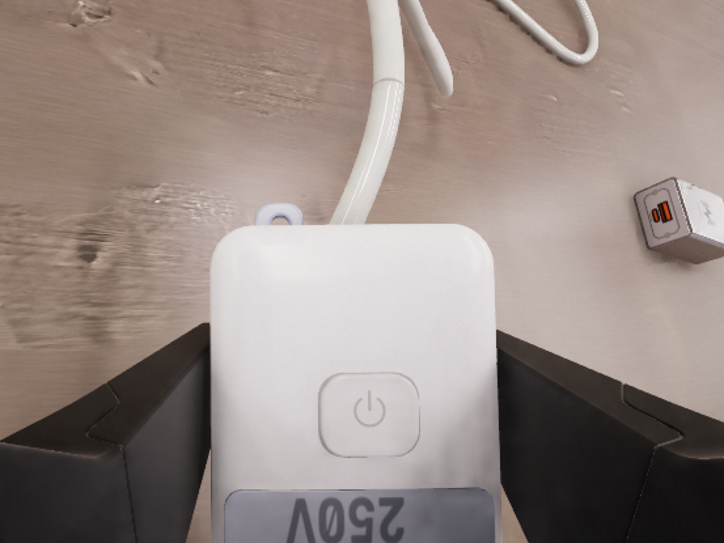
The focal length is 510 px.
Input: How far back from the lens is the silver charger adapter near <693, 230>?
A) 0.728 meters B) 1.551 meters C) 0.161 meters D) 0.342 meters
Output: D)
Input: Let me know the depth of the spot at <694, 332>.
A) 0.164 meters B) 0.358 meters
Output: B)
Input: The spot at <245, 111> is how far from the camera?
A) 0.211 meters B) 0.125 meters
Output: A)
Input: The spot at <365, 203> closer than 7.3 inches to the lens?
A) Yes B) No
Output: A)
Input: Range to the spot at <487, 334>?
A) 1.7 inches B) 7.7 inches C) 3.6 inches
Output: C)
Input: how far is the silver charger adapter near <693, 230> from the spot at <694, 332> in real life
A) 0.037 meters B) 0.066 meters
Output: B)
